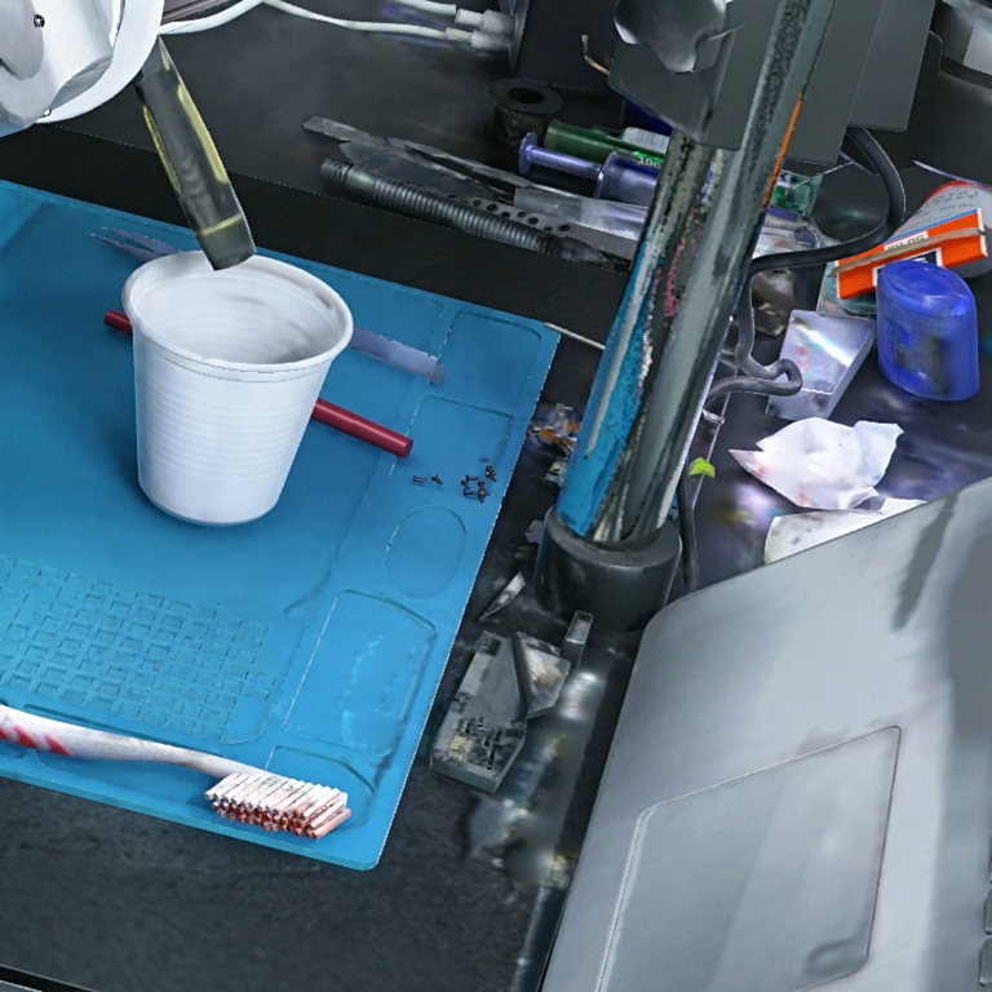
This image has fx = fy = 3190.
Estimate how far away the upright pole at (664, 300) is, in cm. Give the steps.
Physical size ≈ 3.3 cm
Opposite edges: (622, 288), (732, 319)
Apparent size = √((732 − 622)² + (319 − 288)²) = 114 px
Depth = focal length × physical size / apparent size = 3190 × 3.3 / 114 = 92.3 cm
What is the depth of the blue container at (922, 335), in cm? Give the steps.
Physical size ≈ 4.1 cm
Opposite edges: (926, 262), (926, 369)
Apparent size = 369 − 262 = 107 px
Depth = focal length × physical size / apparent size = 3190 × 4.1 / 107 = 122.2 cm
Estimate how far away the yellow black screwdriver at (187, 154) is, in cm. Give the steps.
Physical size ≈ 1.6 cm
Opposite edges: (164, 165), (212, 144)
Apparent size = √((212 − 164)² + (165 − 144)²) = 52 px
Depth = focal length × physical size / apparent size = 3190 × 1.6 / 52 = 98.2 cm
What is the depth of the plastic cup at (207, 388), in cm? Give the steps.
Physical size ≈ 5.7 cm
Opposite edges: (135, 395), (325, 377)
Apparent size = √((325 − 135)² + (395 − 377)²) = 191 px
Depth = focal length × physical size / apparent size = 3190 × 5.7 / 191 = 95.2 cm
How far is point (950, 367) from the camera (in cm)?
116.7
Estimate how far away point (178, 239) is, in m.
1.132
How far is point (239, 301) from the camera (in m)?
0.989
